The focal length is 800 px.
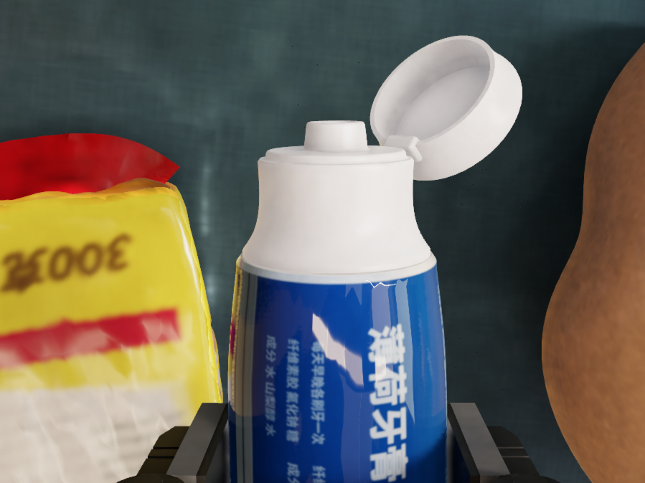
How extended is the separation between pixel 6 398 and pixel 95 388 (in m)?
0.027

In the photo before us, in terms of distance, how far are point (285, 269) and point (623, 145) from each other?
15.5 centimetres

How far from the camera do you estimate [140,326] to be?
9.82 inches

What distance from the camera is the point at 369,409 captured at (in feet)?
0.437

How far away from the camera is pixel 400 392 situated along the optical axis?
13.5 cm

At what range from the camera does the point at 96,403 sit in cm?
25.2

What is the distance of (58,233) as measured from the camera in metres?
0.248

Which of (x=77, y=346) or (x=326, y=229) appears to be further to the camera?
(x=77, y=346)

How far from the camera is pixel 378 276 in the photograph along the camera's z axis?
131mm

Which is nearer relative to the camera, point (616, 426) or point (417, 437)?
point (417, 437)

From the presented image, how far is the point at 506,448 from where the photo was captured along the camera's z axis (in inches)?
5.86

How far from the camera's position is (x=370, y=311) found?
0.429 ft

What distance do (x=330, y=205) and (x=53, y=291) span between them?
14.6 centimetres

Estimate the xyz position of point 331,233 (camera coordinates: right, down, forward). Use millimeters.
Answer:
(2, -1, 133)

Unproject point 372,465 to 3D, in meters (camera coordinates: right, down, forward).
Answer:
(0.008, 0.038, 0.135)

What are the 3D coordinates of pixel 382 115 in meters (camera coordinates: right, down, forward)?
(0.013, -0.027, 0.170)

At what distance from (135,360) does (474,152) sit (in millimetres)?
142

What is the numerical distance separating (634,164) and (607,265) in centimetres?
3.2

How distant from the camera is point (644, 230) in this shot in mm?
227

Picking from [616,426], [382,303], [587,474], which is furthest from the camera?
[587,474]

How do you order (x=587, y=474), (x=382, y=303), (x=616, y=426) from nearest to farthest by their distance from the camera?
(x=382, y=303) → (x=616, y=426) → (x=587, y=474)

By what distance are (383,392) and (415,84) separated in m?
0.073

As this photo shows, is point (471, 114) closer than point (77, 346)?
Yes
